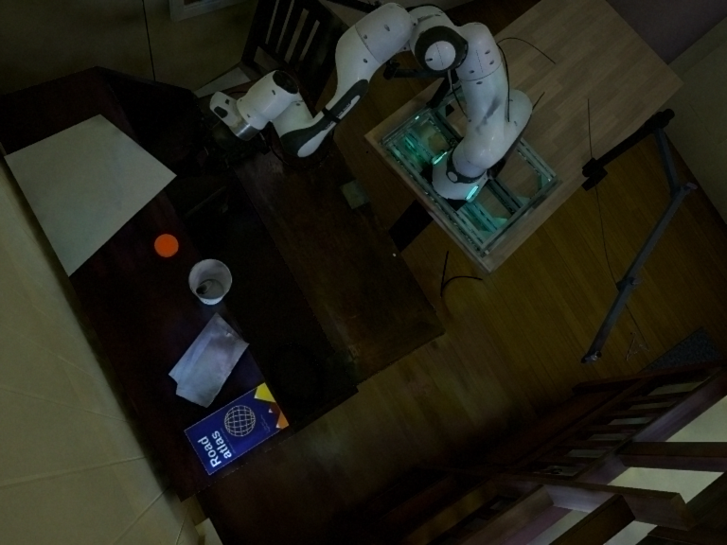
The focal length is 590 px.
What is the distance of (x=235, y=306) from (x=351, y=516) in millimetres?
1026

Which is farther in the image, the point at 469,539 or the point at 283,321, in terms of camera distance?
the point at 283,321

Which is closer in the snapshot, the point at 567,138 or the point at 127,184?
the point at 127,184

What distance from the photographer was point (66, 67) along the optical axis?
2029 millimetres

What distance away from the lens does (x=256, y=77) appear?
219.3 centimetres

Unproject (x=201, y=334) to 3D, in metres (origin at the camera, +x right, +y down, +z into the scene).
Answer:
(-0.362, 0.138, 1.311)

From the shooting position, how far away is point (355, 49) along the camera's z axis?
1.34 m

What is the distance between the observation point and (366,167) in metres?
2.74

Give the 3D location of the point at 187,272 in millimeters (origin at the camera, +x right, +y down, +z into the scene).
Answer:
(-401, -1, 1344)

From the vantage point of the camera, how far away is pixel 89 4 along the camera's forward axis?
72.08 inches

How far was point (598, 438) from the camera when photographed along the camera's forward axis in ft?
6.41

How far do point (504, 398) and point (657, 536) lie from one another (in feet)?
4.82

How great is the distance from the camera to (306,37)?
2.00m

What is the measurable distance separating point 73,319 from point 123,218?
0.847ft

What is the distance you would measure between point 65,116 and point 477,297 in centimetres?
185.7

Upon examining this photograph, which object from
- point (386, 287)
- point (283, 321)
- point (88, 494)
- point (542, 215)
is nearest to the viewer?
point (88, 494)

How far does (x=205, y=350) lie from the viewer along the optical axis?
51.19 inches
